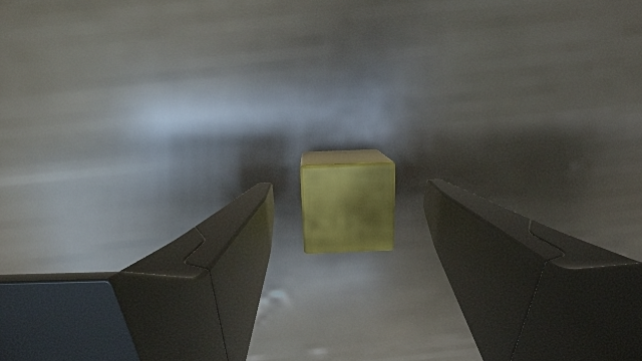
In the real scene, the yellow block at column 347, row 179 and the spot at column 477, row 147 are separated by 5.8 centimetres, point to point.
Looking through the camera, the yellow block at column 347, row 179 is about 10.1 centimetres away.
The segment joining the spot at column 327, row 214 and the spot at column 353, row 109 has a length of 4.1 centimetres.
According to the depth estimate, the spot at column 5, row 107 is 12.0 centimetres from the camera.
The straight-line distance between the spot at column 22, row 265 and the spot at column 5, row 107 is 5.8 centimetres.
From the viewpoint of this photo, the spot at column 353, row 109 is 12.3 centimetres away.
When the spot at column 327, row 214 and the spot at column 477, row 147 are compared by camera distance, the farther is the spot at column 477, row 147.
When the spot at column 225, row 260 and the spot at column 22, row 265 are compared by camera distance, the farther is the spot at column 22, row 265.
